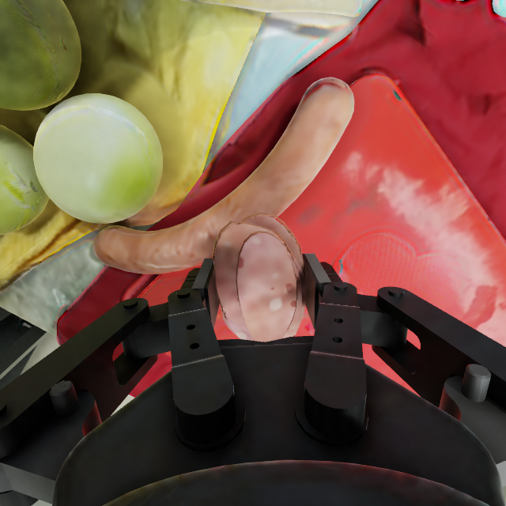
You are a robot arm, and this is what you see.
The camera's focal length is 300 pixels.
(1) Is the gap between the fingertips and the whole pink sausage @ (152, 256) smaller than 200 millimeters?
A: No B: Yes
Solution: B: Yes
(2) Is the gap between the fingertips and the pale green round produce @ (81, 151) smaller than 50 millimeters?
A: No B: Yes
Solution: A: No
